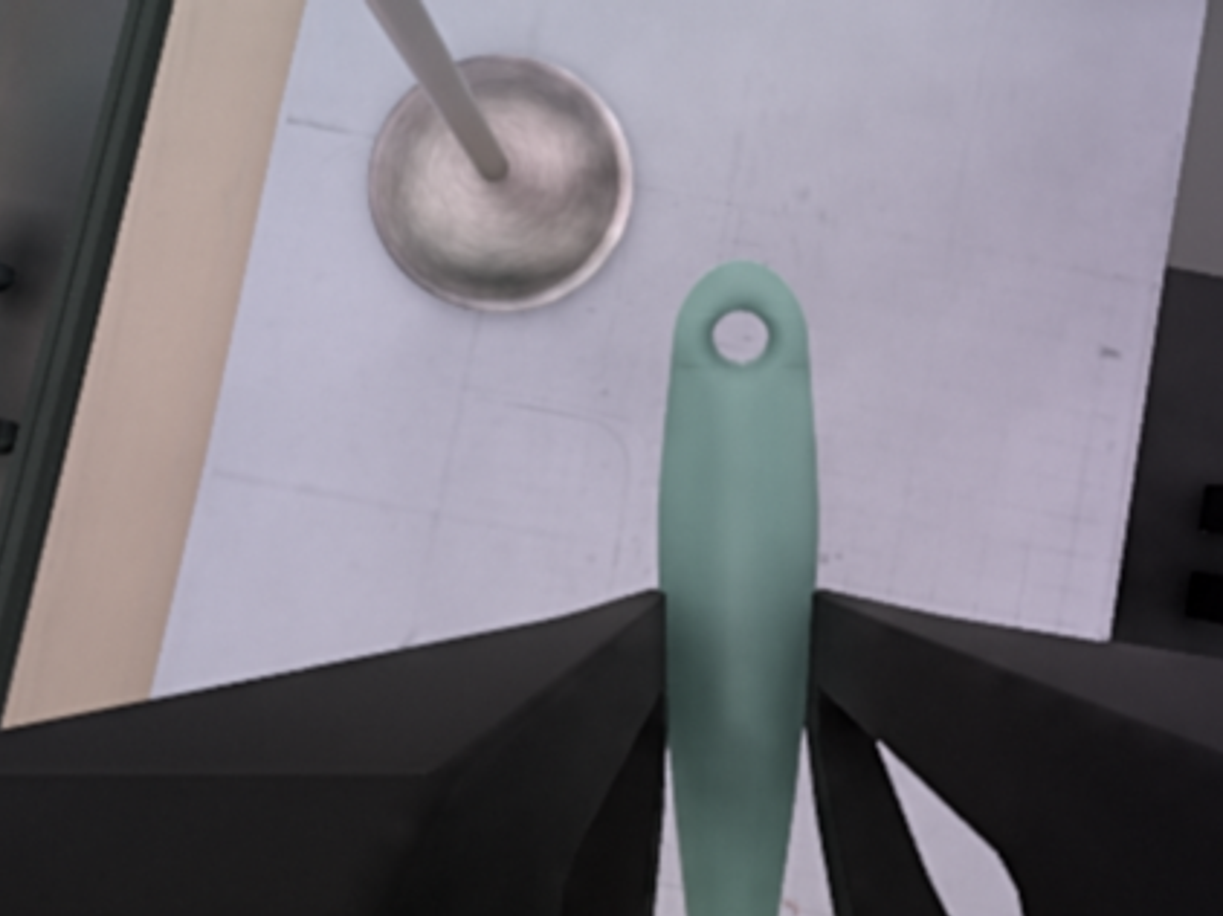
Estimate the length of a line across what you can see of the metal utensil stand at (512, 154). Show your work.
Physical size ≈ 14.4 cm
Opposite edges: (370, 157), (628, 153)
Size in the image = √((628 − 370)² + (157 − 153)²) = 258 px
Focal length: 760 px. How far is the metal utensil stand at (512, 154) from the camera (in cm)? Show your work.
Distance from the camera = focal length × physical size / size in the image = 760 × 14.4 / 258 = 42.4 cm
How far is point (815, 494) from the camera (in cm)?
8.4
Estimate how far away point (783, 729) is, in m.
0.092
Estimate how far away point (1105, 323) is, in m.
0.427
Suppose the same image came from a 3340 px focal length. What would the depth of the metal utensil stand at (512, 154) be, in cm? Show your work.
Distance from the camera = focal length × physical size / size in the image = 3340 × 14.4 / 258 = 186.4 cm
